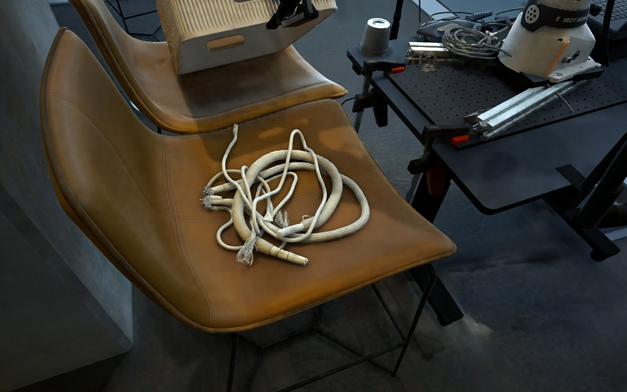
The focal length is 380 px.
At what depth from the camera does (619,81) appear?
94.8 centimetres

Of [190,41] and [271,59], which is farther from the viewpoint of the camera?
[271,59]

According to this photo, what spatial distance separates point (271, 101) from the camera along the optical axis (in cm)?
83.4

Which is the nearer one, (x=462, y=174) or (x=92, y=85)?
(x=92, y=85)

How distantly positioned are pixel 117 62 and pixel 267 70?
0.42 metres

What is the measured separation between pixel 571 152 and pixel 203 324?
2.534 ft

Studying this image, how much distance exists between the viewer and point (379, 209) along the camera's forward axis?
2.239ft

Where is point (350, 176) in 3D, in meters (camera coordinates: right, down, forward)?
(0.074, -0.039, 0.746)

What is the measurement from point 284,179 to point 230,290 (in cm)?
25.0

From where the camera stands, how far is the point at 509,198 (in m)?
0.69

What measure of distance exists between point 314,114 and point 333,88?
0.323ft

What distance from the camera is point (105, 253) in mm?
351

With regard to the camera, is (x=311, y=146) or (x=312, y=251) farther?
(x=311, y=146)

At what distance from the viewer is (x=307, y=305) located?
0.55 meters

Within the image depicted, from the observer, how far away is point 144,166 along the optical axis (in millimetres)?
619

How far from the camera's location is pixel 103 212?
0.34 metres

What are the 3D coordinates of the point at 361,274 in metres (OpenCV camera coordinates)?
(0.073, 0.118, 0.572)
